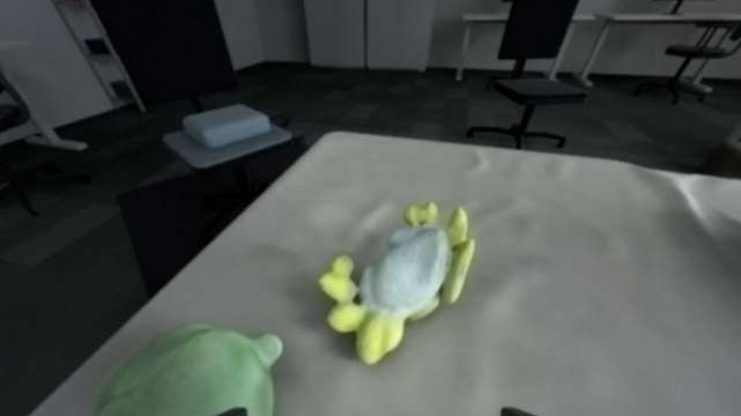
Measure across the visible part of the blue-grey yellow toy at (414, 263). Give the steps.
Physical size ≈ 12.9 cm
Edge pixels: (333, 328), (466, 223)
Size in the image = sqrt((466 - 333)^2 + (328 - 223)^2) = 169 px
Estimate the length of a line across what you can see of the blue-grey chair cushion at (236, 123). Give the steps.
Physical size ≈ 33.8 cm
Edge pixels: (189, 135), (266, 117)
Size in the image = sqrt((266 - 189)^2 + (135 - 117)^2) = 79 px
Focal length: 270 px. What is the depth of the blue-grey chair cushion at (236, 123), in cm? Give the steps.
Depth = focal length * physical size / size in the image = 270 * 33.8 / 79 = 115.5 cm
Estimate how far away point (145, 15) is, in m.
1.032
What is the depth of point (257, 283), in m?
0.246
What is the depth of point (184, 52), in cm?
116.3
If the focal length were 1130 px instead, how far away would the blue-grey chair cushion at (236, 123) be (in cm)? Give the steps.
Depth = focal length * physical size / size in the image = 1130 * 33.8 / 79 = 483.5 cm
